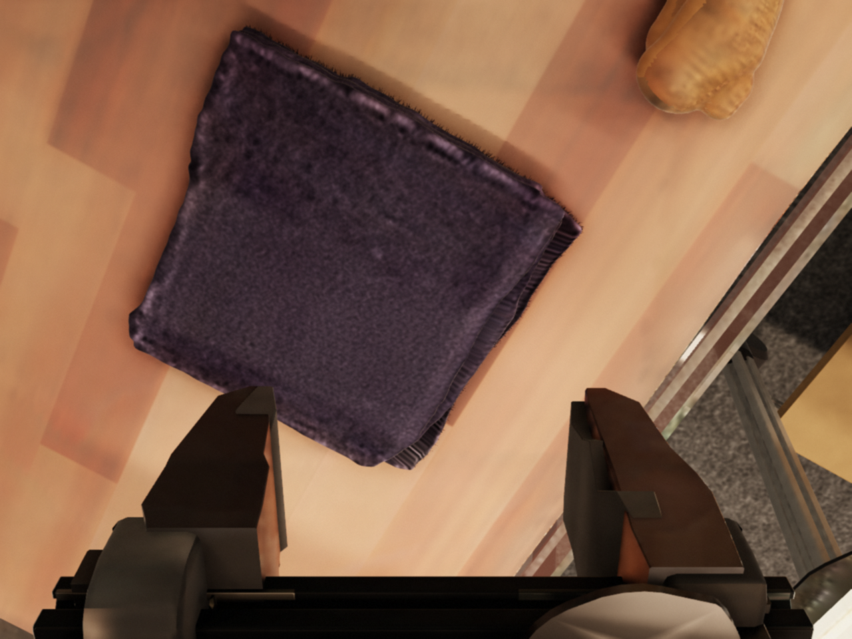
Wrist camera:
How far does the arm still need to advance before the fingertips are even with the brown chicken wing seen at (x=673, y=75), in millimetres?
It's 80 millimetres.
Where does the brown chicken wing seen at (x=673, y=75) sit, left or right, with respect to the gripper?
That's right.
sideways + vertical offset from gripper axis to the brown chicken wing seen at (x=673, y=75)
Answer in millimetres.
Move 58 millimetres to the right and 52 millimetres up.
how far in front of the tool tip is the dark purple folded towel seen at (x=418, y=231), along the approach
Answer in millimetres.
Roughly 97 millimetres ahead of the tips.
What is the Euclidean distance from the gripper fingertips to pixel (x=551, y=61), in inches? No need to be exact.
5 inches from the fingertips.
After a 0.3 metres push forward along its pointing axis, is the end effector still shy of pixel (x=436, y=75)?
no
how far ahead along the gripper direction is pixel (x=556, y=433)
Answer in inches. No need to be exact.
Pixel (x=556, y=433): 4 inches.
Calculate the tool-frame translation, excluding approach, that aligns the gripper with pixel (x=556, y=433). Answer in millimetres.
To center pixel (x=556, y=433) on the tool axis, the gripper moves 41 millimetres to the right and 61 millimetres down.
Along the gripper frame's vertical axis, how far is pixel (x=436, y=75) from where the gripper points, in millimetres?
The TCP, moving up or down in the tool frame to center on pixel (x=436, y=75), needs to go 47 millimetres up.
